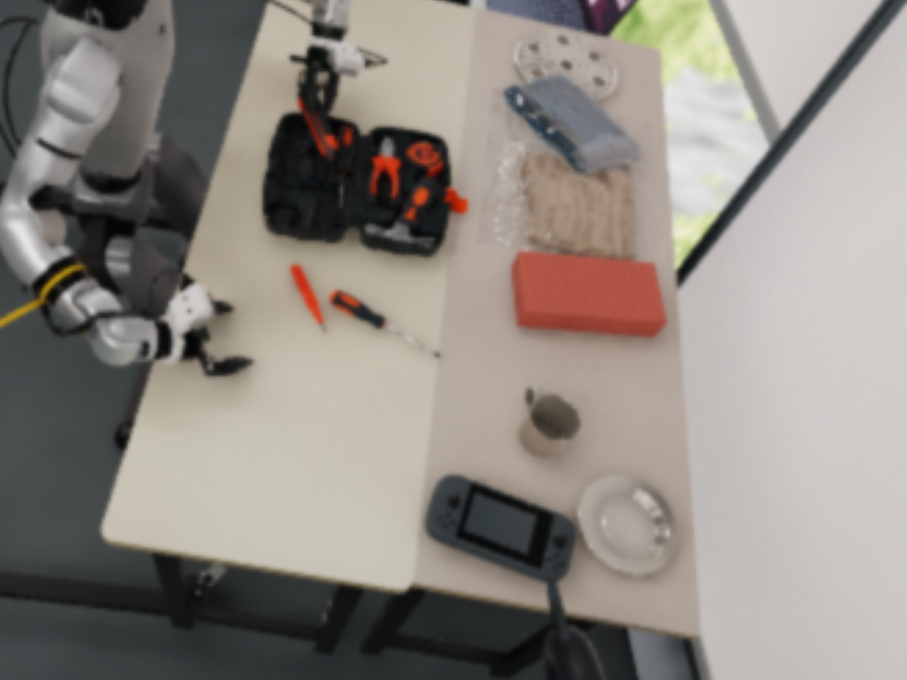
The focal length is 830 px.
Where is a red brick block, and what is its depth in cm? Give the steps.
Position in the image: (543, 299)
Opposite edges: (514, 288), (660, 300)
Span in the image = √((660 - 514)² + (300 - 288)²) = 146 px
Real span ≈ 22.8 cm
Depth = focal length · real span / span in the image = 830 · 22.8 / 146 = 129.6 cm
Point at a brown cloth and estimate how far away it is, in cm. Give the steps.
Position in the image: (604, 208)
Opposite edges: (484, 166), (654, 192)
Span in the image = √((654 - 484)² + (192 - 166)²) = 172 px
Real span ≈ 29.7 cm
Depth = focal length · real span / span in the image = 830 · 29.7 / 172 = 143.3 cm
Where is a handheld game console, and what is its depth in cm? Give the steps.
Position in the image: (485, 526)
Opposite edges: (428, 501), (572, 556)
Span in the image = √((572 - 428)² + (556 - 501)²) = 154 px
Real span ≈ 19.3 cm
Depth = focal length · real span / span in the image = 830 · 19.3 / 154 = 104.0 cm
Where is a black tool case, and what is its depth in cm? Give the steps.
Position in the image: (308, 192)
Opposite edges: (268, 171), (466, 201)
Span in the image = √((466 - 268)² + (201 - 171)²) = 200 px
Real span ≈ 32.5 cm
Depth = focal length · real span / span in the image = 830 · 32.5 / 200 = 134.9 cm
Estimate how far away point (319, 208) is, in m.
1.312
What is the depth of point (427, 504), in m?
1.097
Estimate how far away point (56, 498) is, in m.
1.803
